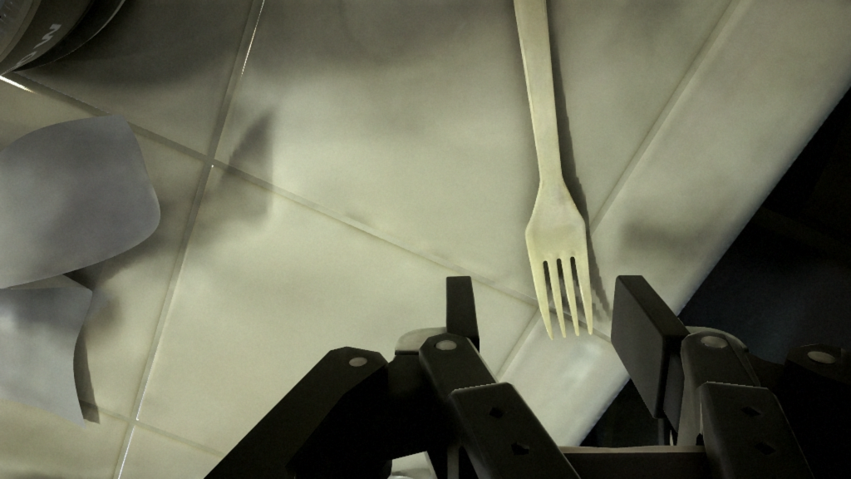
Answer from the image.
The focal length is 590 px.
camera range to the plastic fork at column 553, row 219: 23.6 cm
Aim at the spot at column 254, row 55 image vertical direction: Up
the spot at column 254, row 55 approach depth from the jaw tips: 7.4 cm
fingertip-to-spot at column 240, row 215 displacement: 11.4 cm left, 0.2 cm up, 8.1 cm forward
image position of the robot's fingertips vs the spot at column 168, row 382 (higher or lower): Higher
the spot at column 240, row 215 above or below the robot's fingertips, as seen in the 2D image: Above
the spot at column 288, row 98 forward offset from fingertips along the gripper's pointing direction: 7.5 cm
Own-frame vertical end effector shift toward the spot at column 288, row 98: Up
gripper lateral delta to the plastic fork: 1.6 cm right
